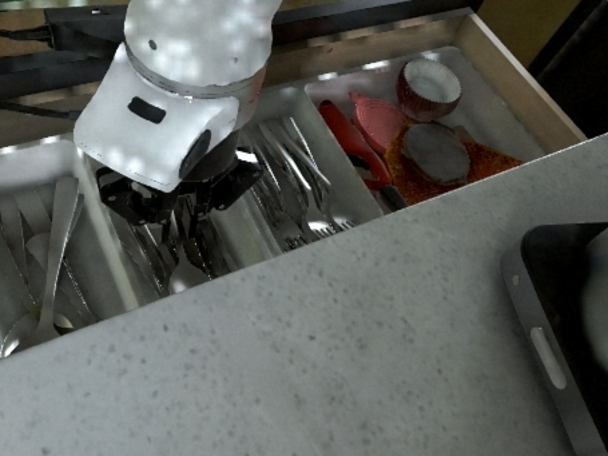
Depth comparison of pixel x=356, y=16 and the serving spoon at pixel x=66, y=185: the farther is pixel x=356, y=16.
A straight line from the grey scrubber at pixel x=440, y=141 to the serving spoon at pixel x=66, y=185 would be 415 millimetres long.
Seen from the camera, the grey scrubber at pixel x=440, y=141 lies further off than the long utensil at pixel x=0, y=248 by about 187 millimetres.
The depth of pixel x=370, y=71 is 676 millimetres.
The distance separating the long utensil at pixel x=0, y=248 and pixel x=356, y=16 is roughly 431 millimetres.
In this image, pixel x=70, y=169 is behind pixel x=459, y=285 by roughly 133 millimetres.
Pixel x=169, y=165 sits 302 millimetres from the camera.
